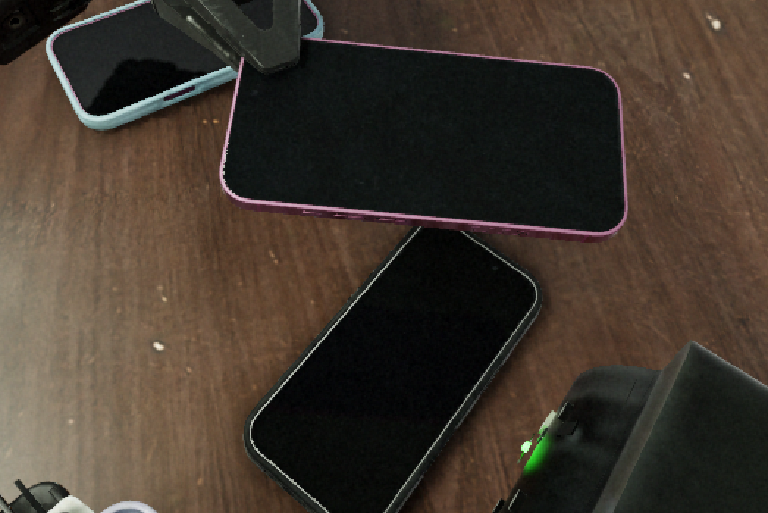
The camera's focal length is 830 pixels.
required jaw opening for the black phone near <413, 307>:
7.0 cm
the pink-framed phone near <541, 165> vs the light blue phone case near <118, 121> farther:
The light blue phone case
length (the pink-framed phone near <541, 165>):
14.7 cm
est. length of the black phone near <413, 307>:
14.5 cm
